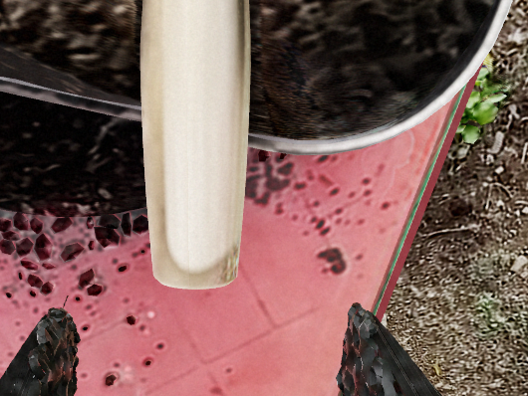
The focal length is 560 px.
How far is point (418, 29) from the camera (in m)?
0.188
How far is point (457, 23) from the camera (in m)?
0.189
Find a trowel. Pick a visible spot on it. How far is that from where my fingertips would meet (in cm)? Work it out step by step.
Where the fingertips would meet: pixel (207, 325), depth: about 11.2 cm
Trowel: pixel (186, 70), depth: about 15.3 cm
Ahead = object depth - fingertip depth = 15.3 - 11.2 = 4.1 cm
Right of the fingertips: about -0.4 cm
Down from the fingertips: about -6.0 cm
Straight-line distance = sqrt(ahead^2 + right^2 + down^2) = sqrt(4.1^2 + (-0.4)^2 + (-6.0)^2) = 7.3 cm
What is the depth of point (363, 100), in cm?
19.8
